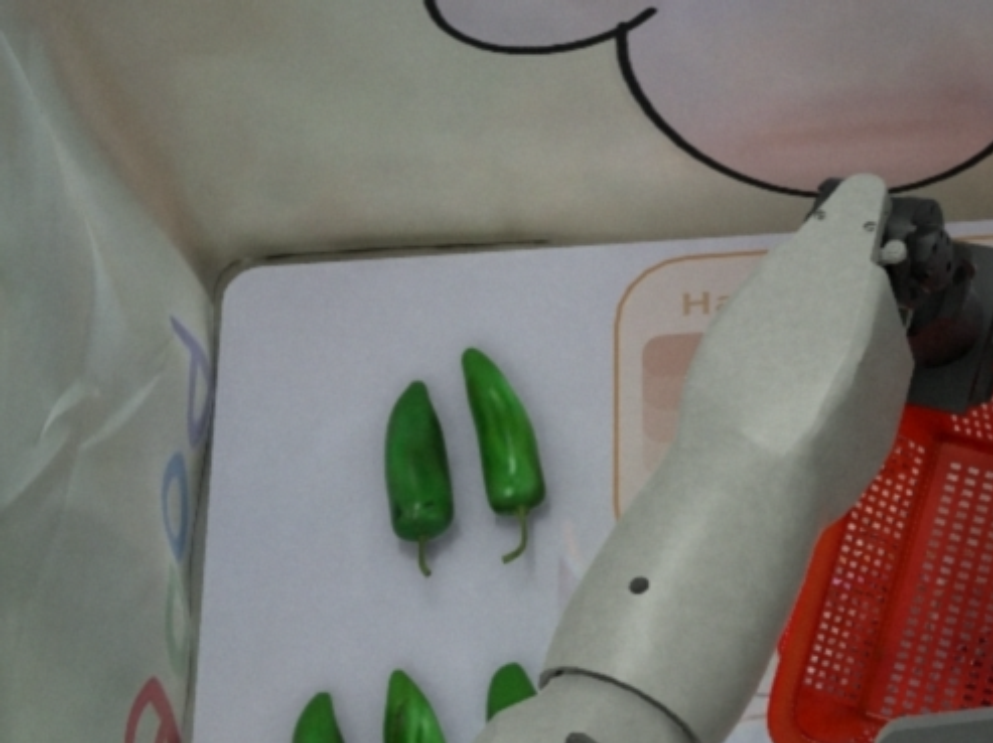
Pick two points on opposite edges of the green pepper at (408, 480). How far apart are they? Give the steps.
Real span ≈ 4.4 cm
Opposite edges: (384, 483), (450, 475)
Span in the image = sqrt((450 - 384)^2 + (483 - 475)^2) = 66 px
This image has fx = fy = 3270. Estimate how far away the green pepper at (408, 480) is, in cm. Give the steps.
Distance = focal length * real span / span in the image = 3270 * 4.4 / 66 = 218.0 cm
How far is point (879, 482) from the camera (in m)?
2.007
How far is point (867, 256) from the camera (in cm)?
172.6
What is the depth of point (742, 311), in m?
1.725
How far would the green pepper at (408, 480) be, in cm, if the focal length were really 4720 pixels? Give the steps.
Distance = focal length * real span / span in the image = 4720 * 4.4 / 66 = 314.7 cm
